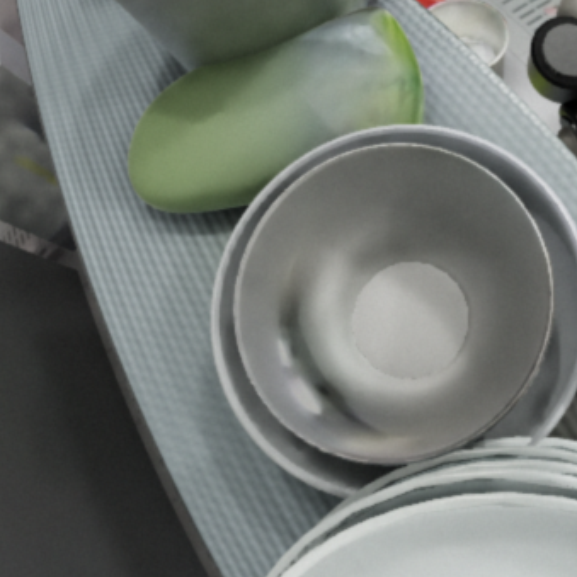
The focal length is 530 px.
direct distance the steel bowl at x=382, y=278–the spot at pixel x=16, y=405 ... 1.411m
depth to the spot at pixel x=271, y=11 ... 0.259m
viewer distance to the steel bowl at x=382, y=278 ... 0.262m
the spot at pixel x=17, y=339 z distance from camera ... 1.531m
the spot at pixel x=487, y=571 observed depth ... 0.166m
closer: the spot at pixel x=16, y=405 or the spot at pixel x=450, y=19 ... the spot at pixel x=450, y=19
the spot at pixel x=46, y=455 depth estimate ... 1.348m
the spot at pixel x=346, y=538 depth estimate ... 0.157m
